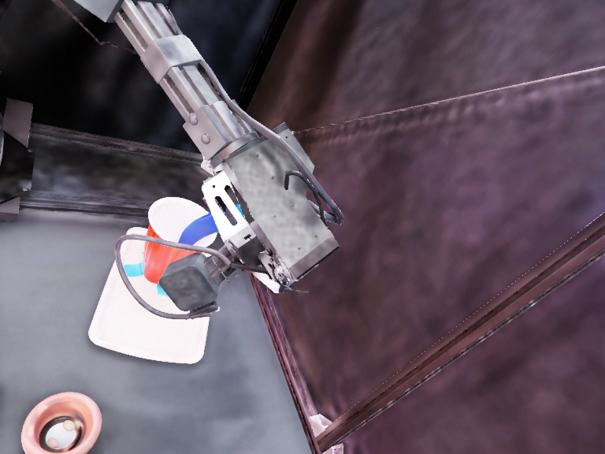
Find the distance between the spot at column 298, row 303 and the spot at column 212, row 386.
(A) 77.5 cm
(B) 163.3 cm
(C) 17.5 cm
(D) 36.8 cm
C
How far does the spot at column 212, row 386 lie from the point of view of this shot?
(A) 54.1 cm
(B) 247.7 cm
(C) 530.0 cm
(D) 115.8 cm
A
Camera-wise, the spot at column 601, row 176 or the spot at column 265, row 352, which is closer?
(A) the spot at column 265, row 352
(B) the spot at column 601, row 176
B
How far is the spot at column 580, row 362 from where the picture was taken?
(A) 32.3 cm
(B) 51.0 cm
A
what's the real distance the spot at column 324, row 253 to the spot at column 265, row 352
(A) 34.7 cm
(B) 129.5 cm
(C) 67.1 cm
A
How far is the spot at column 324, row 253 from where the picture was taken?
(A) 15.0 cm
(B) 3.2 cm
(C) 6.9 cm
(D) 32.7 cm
D
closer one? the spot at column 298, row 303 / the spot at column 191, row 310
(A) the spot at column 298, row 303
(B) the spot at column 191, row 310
B
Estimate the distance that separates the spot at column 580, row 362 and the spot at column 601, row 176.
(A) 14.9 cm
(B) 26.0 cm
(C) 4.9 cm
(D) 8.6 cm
A
